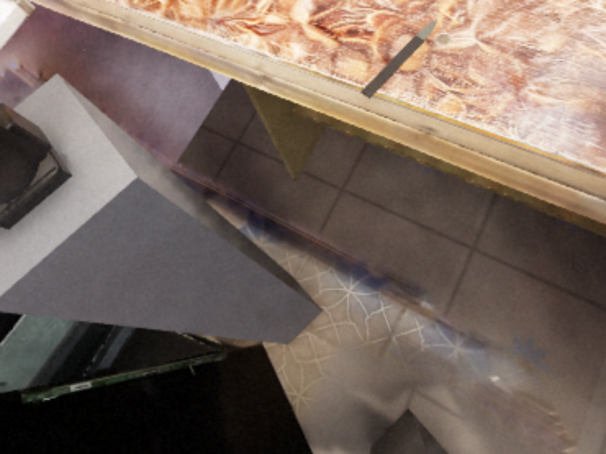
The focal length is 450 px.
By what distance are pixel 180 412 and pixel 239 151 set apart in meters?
0.887

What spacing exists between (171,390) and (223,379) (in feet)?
0.633

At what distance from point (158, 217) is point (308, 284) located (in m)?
1.058

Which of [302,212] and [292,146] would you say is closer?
[292,146]

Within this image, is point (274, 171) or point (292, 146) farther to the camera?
point (274, 171)

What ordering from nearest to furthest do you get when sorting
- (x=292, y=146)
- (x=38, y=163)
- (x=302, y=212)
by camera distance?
(x=38, y=163) → (x=292, y=146) → (x=302, y=212)

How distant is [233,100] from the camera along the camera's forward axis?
1628 mm

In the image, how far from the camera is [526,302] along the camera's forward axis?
1.314 metres

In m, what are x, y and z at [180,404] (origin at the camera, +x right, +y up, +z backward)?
(-0.259, -0.349, -0.976)

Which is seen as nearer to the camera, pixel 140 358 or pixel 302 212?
pixel 140 358

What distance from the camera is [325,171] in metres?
1.499

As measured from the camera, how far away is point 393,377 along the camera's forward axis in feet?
4.336

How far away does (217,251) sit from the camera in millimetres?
525

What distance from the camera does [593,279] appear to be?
1.301 metres

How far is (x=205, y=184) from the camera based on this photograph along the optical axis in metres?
1.559

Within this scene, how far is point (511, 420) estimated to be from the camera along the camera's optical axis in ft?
4.125

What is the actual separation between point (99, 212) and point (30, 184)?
5.3cm

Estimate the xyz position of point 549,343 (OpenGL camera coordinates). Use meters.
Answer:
(0.639, -0.283, -1.283)

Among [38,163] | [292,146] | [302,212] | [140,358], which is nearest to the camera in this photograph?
[38,163]

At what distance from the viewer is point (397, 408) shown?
1303 millimetres

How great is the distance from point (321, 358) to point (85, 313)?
1.015m

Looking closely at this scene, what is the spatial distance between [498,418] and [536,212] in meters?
0.569

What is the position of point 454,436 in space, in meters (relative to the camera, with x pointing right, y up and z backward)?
(0.376, -0.511, -1.268)
